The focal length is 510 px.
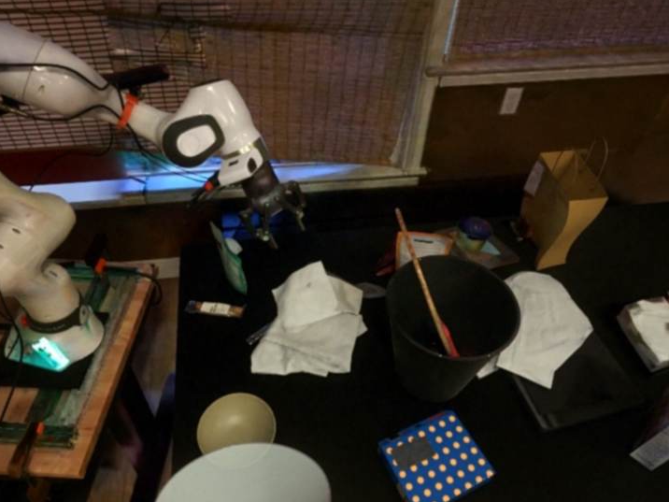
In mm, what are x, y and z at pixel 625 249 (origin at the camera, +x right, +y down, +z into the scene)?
(908, -6, 1603)

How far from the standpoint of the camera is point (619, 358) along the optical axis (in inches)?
52.01

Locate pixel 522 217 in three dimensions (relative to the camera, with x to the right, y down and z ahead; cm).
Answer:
(58.4, -10.4, 158.8)

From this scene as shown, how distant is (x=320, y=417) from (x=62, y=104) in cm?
82.3

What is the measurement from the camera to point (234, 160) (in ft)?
3.122

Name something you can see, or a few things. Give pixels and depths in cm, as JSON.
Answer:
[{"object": "dark rectangular slab", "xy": [580, 376], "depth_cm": 124.4}, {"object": "racket", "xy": [449, 341], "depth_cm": 118.3}, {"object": "brown paper bag", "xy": [556, 203], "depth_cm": 141.0}, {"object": "white cloth", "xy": [303, 353], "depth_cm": 125.4}, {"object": "blue box", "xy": [426, 467], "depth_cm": 106.2}]

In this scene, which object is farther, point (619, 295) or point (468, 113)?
point (468, 113)

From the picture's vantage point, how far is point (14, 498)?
1616mm

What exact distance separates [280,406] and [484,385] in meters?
0.496

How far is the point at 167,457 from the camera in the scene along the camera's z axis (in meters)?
1.830

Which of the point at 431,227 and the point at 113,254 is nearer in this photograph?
the point at 431,227

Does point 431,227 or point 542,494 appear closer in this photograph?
point 542,494

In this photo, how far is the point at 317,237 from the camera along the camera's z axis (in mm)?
1573

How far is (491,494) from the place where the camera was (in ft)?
3.512

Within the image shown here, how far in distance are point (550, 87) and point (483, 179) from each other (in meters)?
0.478

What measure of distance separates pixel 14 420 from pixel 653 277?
174.1 centimetres

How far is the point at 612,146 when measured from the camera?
2.335 metres

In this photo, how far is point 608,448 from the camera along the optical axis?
115.4 cm
